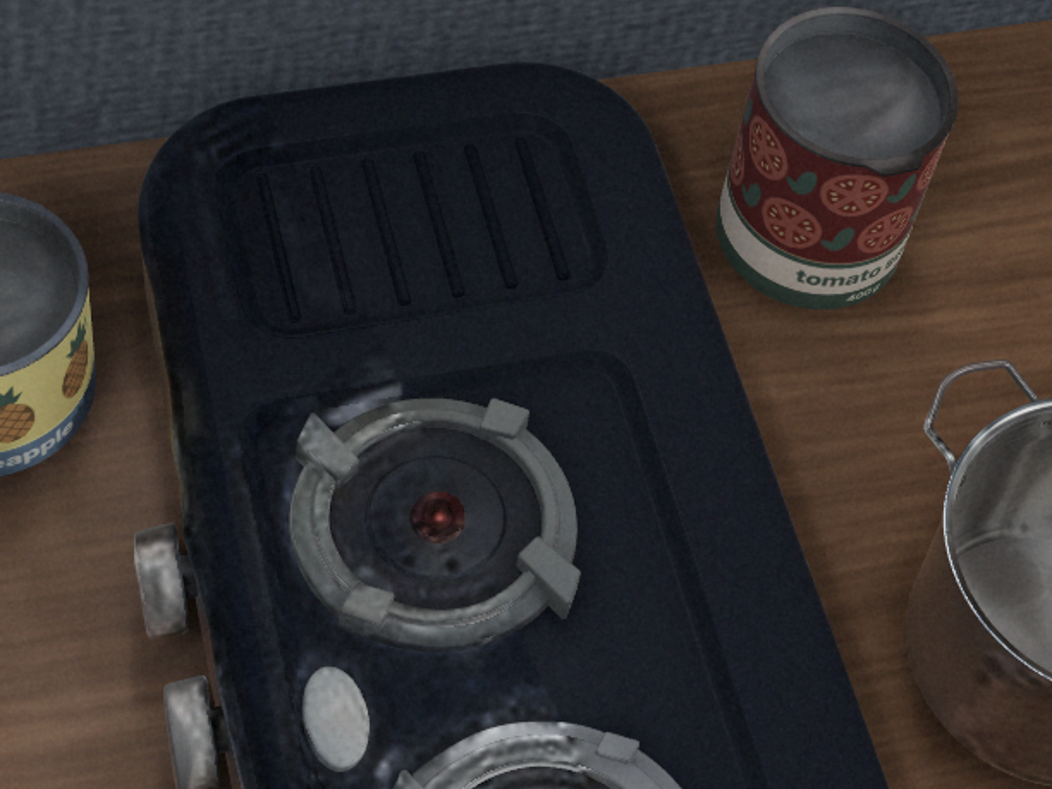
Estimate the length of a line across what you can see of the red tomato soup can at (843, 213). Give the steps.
Physical size ~ 6.0 cm
Edges: (727, 176), (909, 234)
Size in pixels = sqrt((909 - 727)**2 + (234 - 176)**2) = 191 px
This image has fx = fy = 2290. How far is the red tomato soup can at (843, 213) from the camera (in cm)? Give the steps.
Distance from the camera = focal length * physical size / size in pixels = 2290 * 6.0 / 191 = 71.9 cm
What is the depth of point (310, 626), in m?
0.597
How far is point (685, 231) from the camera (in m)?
0.694
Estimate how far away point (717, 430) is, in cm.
64.8
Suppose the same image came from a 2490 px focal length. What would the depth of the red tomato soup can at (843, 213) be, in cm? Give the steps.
Distance from the camera = focal length * physical size / size in pixels = 2490 * 6.0 / 191 = 78.2 cm
